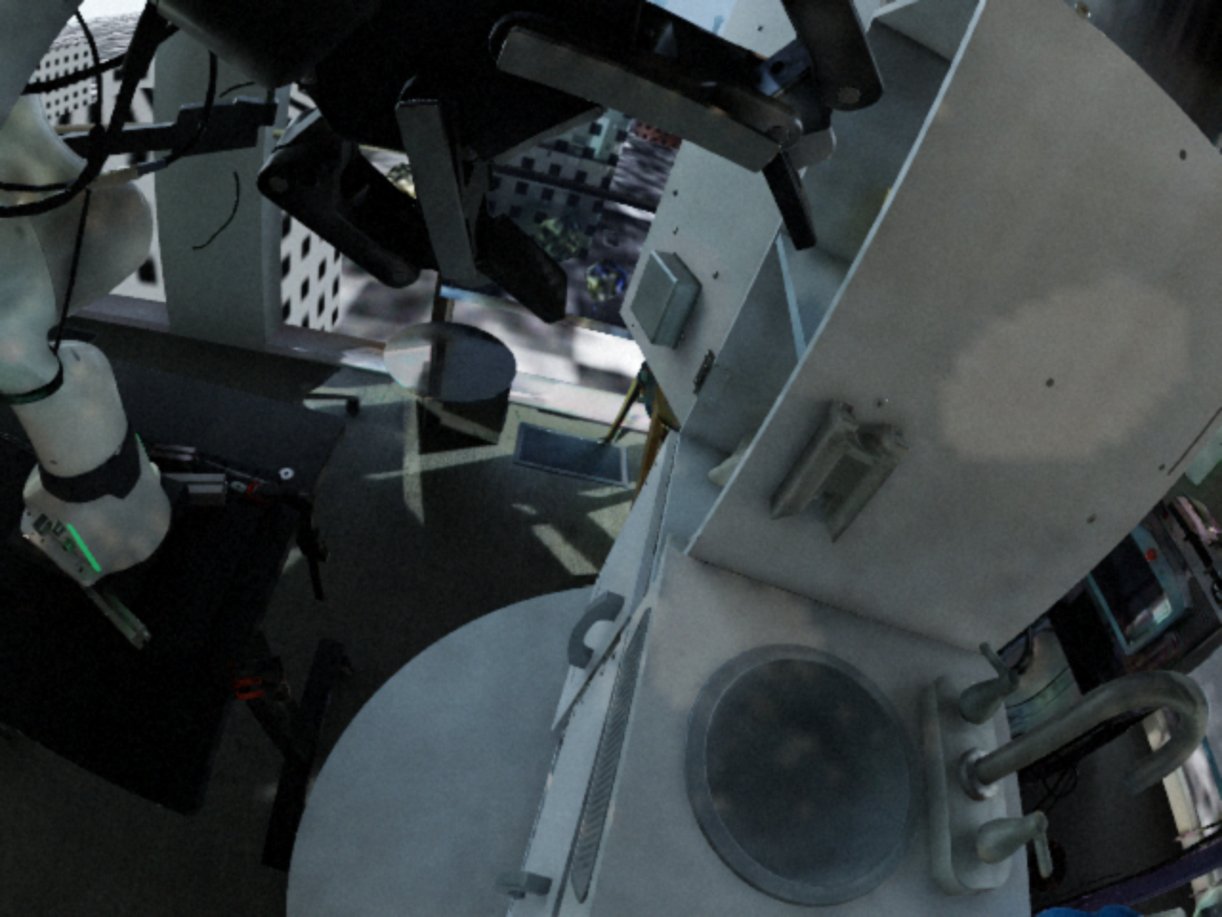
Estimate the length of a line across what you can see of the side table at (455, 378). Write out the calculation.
Real size ~ 38.9 cm
Endpoints: (389, 374), (511, 383)
Size in pixels = sqrt((511 - 389)**2 + (383 - 374)**2) = 122 px
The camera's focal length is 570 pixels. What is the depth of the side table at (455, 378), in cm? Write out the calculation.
Distance = focal length * real size / size in pixels = 570 * 38.9 / 122 = 181.7 cm
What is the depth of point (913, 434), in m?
0.276
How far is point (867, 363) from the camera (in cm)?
25.9
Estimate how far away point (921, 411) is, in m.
0.267
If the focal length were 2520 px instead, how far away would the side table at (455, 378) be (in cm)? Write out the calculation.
Distance = focal length * real size / size in pixels = 2520 * 38.9 / 122 = 803.5 cm
